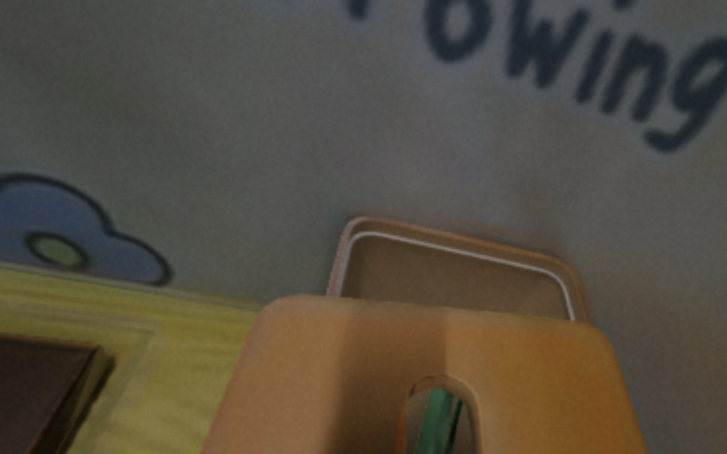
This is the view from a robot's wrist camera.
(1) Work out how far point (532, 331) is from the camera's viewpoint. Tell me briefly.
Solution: Somewhere near 12.0 cm.
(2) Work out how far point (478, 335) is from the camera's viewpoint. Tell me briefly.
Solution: Somewhere near 11.8 cm.
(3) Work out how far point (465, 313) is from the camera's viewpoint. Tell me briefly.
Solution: Somewhere near 12.4 cm.
